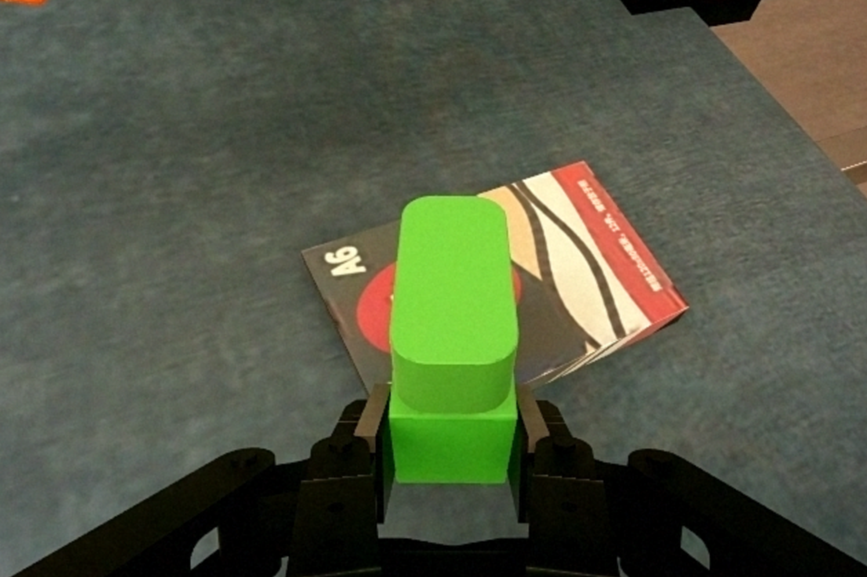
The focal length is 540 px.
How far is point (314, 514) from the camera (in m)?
0.08
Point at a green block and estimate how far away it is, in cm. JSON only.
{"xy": [438, 366], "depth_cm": 11.5}
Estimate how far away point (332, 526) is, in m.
0.08
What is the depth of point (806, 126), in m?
1.44
